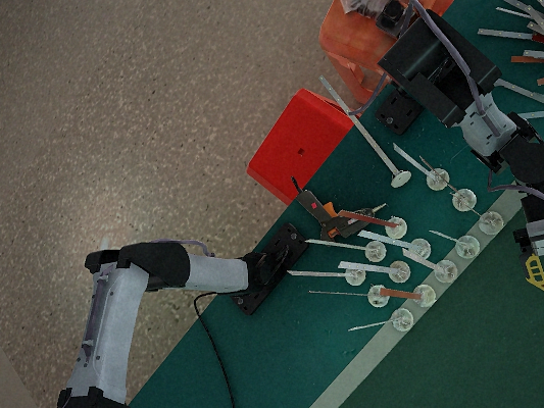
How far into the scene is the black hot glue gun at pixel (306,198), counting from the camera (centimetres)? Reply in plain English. The depth of the black hot glue gun at pixel (306,198) is 120.7 cm.
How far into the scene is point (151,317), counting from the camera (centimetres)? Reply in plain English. The depth of point (151,317) is 226.1 cm.
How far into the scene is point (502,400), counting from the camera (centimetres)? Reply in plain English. The depth of point (502,400) is 102.4 cm.
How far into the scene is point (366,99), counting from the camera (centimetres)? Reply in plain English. The depth of point (366,99) is 191.1 cm.
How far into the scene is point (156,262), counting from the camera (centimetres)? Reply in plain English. The depth of point (156,262) is 84.8 cm.
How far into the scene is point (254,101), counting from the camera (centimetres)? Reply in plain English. The depth of point (254,101) is 219.0 cm.
